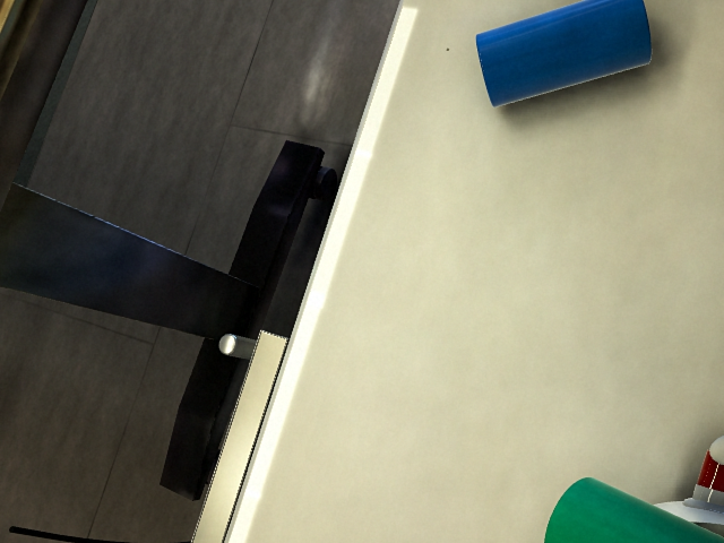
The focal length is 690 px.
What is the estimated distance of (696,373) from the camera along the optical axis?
242 mm

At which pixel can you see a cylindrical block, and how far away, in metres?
(615, 32), 0.249 metres

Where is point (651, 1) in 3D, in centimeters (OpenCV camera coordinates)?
(11.6, -10.8, 27.6)

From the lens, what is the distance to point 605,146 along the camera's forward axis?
27.0 centimetres

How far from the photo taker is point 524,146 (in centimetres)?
28.1

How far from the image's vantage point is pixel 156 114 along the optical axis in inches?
57.73

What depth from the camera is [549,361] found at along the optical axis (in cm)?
26.0

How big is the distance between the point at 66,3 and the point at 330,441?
54.3 centimetres

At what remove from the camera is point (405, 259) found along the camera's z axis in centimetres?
28.8

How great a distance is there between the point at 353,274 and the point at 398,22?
0.118 m

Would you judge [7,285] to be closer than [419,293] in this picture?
No

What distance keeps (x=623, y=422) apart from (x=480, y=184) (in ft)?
0.352

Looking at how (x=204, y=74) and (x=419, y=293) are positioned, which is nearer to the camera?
(x=419, y=293)

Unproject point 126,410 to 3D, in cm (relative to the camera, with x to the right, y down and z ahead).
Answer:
(-45.9, 26.9, 133.5)

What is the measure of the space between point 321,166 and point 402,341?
39.84 inches

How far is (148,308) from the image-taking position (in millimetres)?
875

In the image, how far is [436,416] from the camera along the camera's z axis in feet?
0.885

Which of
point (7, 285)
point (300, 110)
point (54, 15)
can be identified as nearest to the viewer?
point (54, 15)
